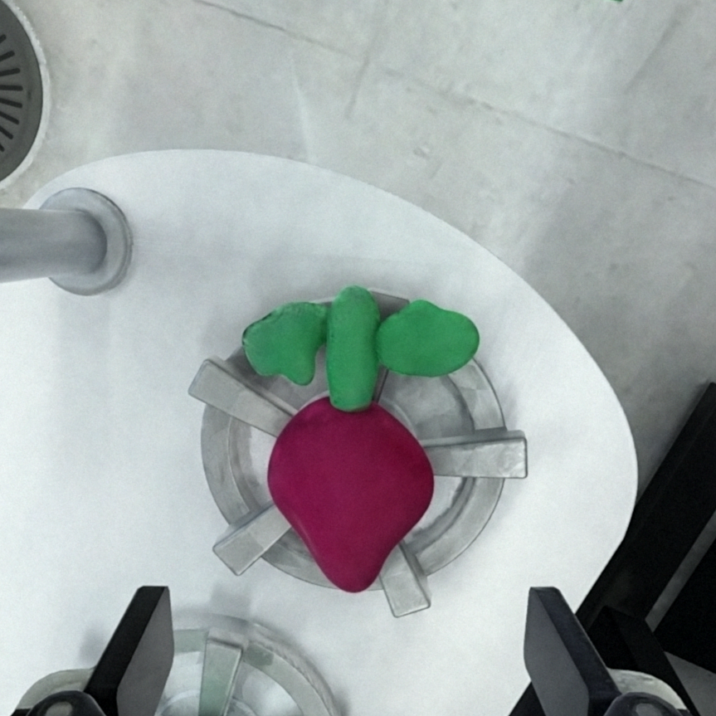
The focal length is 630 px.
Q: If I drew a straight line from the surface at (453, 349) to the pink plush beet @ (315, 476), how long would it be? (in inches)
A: Around 2.5 in.
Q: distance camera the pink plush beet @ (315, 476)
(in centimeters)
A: It's about 21.8 cm away.
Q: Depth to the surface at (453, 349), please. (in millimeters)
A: Roughly 218 mm from the viewpoint.
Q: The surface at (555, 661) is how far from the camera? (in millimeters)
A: It's about 132 mm away.
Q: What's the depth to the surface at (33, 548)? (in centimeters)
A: Close to 30.3 cm.
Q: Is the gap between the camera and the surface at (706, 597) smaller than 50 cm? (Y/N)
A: N.
